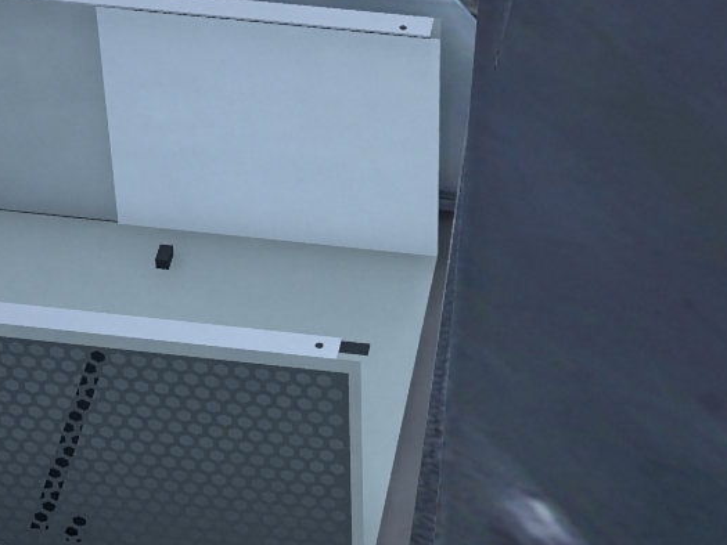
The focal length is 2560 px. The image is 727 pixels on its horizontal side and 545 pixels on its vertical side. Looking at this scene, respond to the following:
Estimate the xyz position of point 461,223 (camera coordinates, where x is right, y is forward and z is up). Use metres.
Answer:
(0.022, 0.577, 0.011)

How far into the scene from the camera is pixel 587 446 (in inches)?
24.10

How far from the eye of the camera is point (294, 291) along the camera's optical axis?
77.6cm

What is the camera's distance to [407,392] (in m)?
0.744

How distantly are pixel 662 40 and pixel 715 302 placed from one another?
2.82 inches

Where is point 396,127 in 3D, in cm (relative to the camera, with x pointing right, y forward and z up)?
(1.0, 75.6, 4.3)

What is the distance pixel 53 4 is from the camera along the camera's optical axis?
2.458 feet

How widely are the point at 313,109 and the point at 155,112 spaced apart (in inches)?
1.90

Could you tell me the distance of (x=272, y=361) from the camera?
632 mm

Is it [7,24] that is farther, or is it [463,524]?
[7,24]

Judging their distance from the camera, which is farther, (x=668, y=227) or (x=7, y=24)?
(x=7, y=24)

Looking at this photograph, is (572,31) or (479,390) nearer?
(572,31)

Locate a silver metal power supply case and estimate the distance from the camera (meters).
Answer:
[76, 343], 0.639 meters

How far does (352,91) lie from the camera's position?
2.458ft

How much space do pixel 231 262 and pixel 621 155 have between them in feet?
0.836

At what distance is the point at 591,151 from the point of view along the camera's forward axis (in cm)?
55.3

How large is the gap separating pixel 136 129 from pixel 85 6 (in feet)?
0.145

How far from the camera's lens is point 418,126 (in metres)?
0.754
